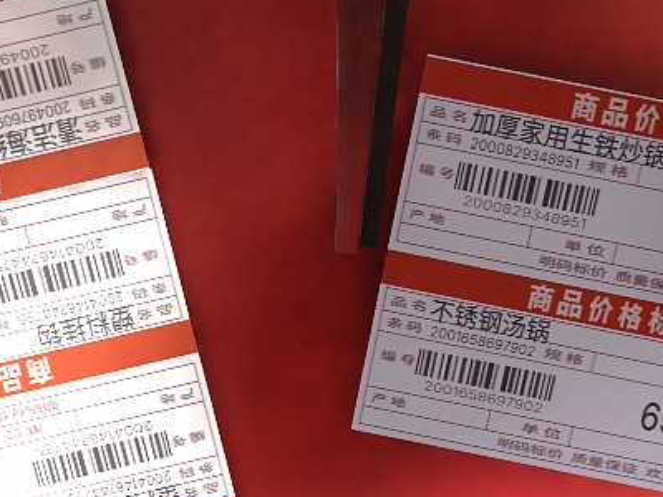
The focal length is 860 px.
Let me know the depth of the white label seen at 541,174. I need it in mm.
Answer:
168 mm
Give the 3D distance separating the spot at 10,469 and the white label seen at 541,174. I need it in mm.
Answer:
122 mm
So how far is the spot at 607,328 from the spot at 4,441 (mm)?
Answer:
124 mm
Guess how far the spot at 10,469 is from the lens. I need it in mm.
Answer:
173 mm
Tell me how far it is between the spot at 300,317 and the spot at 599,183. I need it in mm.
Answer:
65 mm
